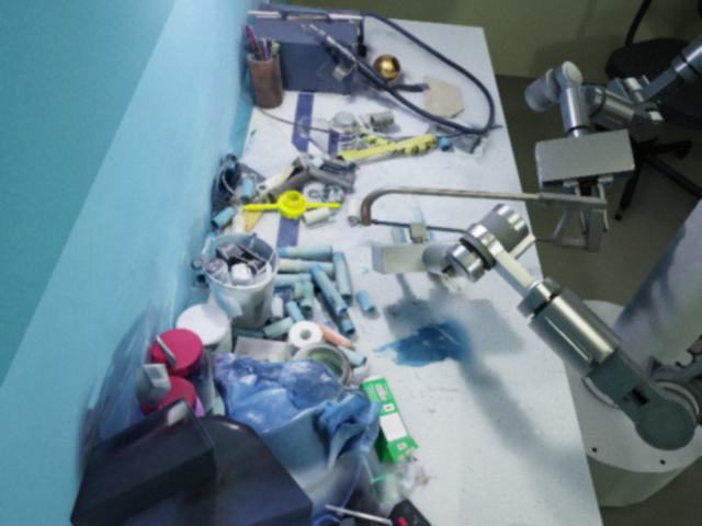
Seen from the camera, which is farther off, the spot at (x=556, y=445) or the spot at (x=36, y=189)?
spot at (x=556, y=445)
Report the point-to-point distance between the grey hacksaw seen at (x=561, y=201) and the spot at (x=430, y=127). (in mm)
455
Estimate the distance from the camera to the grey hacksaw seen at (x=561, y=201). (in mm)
1072
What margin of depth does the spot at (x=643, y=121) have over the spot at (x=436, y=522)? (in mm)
518
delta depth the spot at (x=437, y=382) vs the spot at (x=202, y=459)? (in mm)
345
